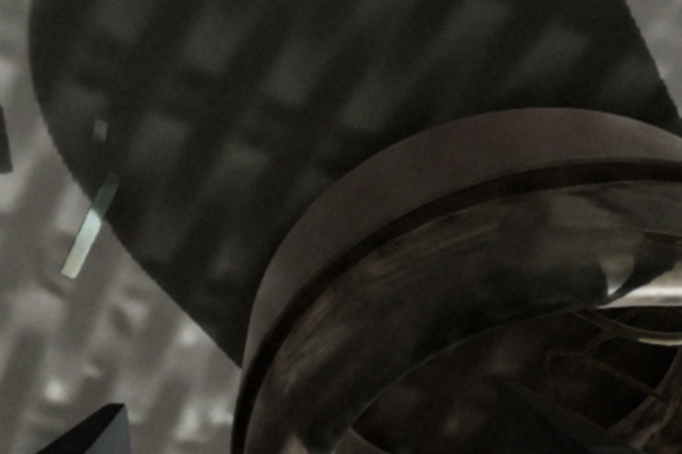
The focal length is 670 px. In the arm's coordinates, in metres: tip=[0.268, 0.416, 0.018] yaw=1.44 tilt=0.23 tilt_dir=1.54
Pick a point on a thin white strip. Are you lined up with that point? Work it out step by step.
Thin white strip: at (75, 263)
Spot straight below the gripper: (282, 351)
Error right in the picture: about -0.038 m
Error up in the picture: about 0.011 m
Picture right, in the arm's axes = (cos(yaw), sin(yaw)) = (cos(1.44), sin(1.44)) = (0.130, 0.991)
Picture up, in the arm's axes = (-sin(yaw), cos(yaw)) = (-0.991, 0.130)
Move = error right * picture right + error up * picture up = -0.038 * (0.130, 0.991) + 0.011 * (-0.991, 0.130) = (-0.016, -0.036) m
Target = tip + move = (0.268, 0.416) + (-0.016, -0.036) = (0.252, 0.380) m
Length of the move = sqrt((-0.016)^2 + (-0.036)^2) = 0.039 m
Lined up (within 0.02 m)? 0.039 >= 0.02, so no
